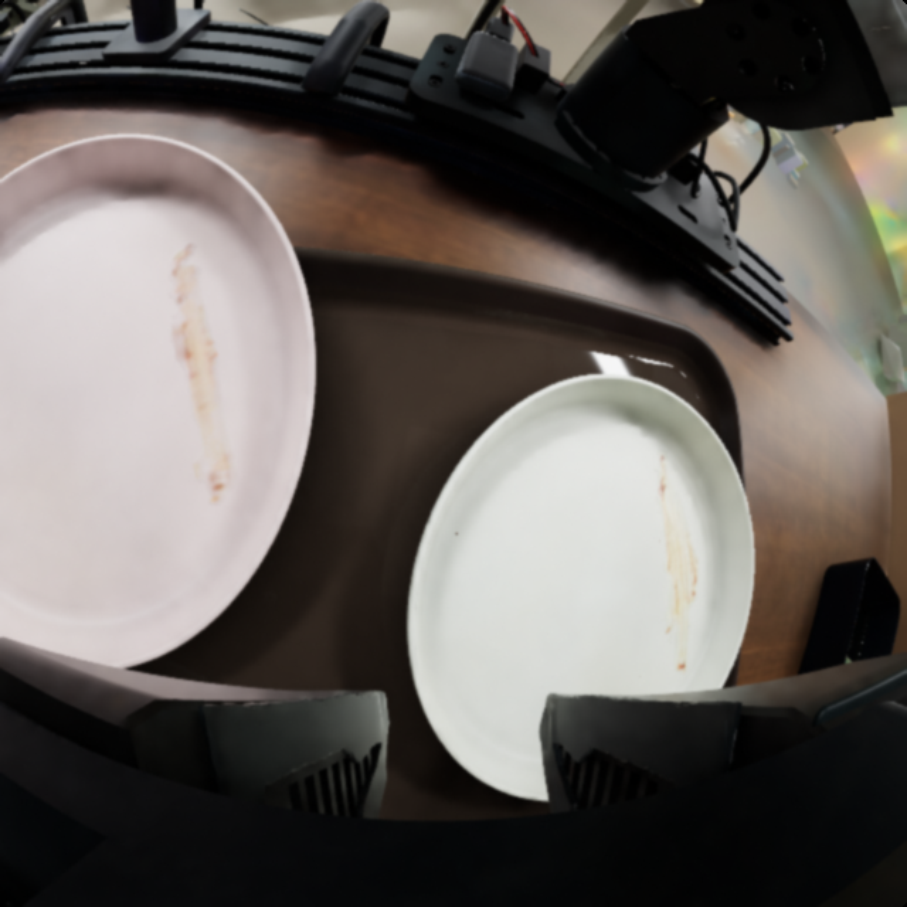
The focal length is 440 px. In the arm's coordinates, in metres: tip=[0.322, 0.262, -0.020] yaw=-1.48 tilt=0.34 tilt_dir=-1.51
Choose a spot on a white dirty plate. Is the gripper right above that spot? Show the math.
White dirty plate: pixel (543, 559)
Where the gripper would land: (411, 655)
Offset right in the picture ~ 0.060 m
Offset up in the picture ~ 0.027 m
Picture right, in the arm's axes = (cos(yaw), sin(yaw)) = (cos(-1.48), sin(-1.48)) = (0.091, -0.996)
Picture up, in the arm's axes = (-sin(yaw), cos(yaw)) = (0.996, 0.091)
Move = offset right * picture right + offset up * picture up = 0.060 * (0.091, -0.996) + 0.027 * (0.996, 0.091) = (0.032, -0.057) m
Target = tip + move = (0.322, 0.262) + (0.032, -0.057) = (0.354, 0.205) m
Length of the move = sqrt(0.032**2 + (-0.057)**2) = 0.065 m
Lined up (within 0.02 m)? 0.065 >= 0.02, so no
